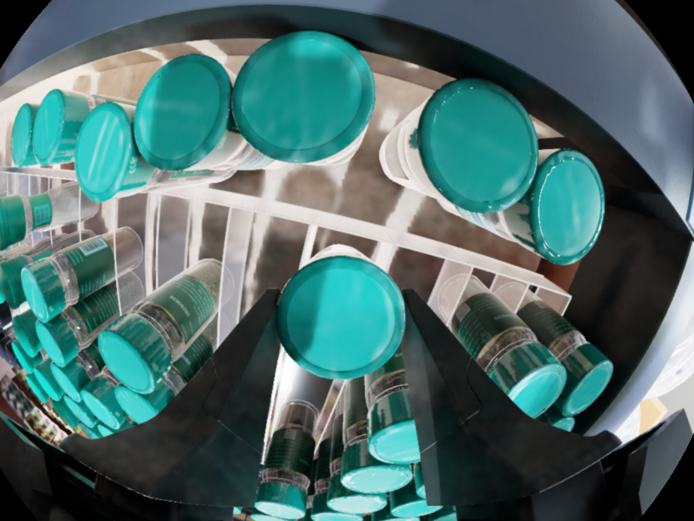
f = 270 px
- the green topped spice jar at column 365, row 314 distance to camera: 8 centimetres
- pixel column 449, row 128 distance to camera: 7 centimetres
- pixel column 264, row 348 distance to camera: 7 centimetres
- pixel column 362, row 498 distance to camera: 12 centimetres
